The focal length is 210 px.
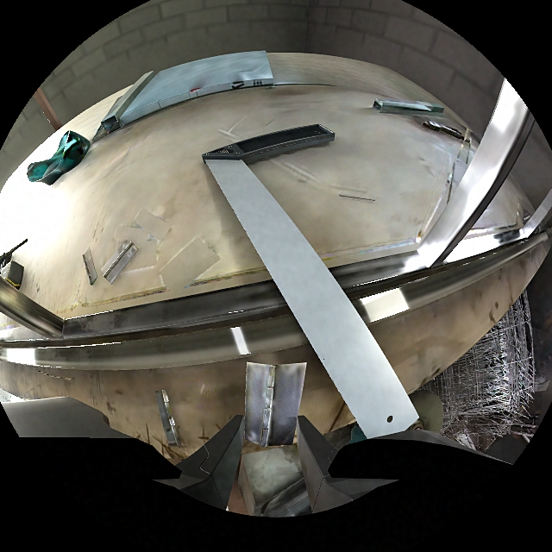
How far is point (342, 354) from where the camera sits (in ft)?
0.407

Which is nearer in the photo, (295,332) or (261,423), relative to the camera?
(261,423)

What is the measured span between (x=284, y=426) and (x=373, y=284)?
0.125 metres

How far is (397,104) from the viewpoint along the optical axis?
12.79 inches

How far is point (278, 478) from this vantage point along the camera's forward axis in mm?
206

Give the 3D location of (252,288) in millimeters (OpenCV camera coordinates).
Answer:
(-18, 9, 156)

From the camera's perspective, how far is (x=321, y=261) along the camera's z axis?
0.155 metres

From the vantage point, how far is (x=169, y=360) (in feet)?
0.418

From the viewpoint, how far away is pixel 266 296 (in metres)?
0.152

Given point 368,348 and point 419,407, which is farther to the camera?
point 419,407

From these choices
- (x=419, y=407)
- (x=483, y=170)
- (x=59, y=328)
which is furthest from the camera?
(x=419, y=407)

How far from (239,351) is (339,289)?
8.2 cm

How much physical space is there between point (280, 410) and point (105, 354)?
14.6 cm

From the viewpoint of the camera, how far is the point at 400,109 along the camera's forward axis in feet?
1.137

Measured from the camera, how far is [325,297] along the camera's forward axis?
14.2cm

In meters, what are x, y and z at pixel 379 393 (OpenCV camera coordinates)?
(0.067, 0.077, 0.110)

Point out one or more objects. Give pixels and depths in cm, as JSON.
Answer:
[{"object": "blue-grey panel", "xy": [208, 82], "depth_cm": 33.2}]

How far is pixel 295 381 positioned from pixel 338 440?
230 millimetres
